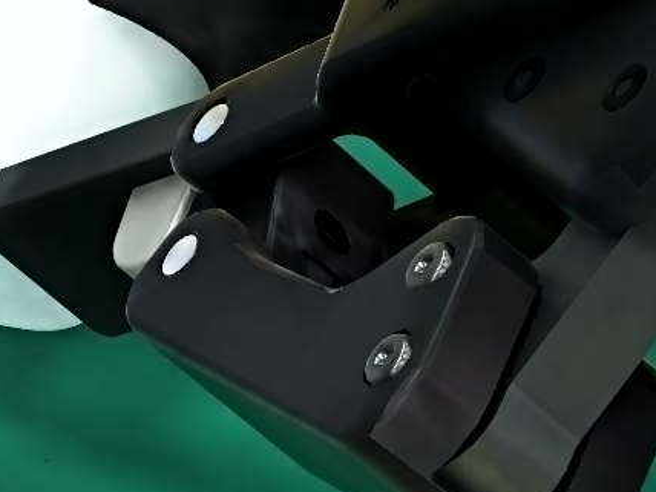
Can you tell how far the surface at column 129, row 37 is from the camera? Approximately 57.3 cm.
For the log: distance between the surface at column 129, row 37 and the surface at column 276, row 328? It comes to 9.1 cm.
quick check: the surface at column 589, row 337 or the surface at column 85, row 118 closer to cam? The surface at column 589, row 337 is closest.
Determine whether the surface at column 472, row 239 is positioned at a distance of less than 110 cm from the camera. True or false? true
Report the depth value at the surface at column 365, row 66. I'd say 50.3 cm.
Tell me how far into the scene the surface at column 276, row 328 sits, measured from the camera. Somewhere near 48.8 cm.
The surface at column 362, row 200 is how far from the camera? It's about 53.0 cm away.
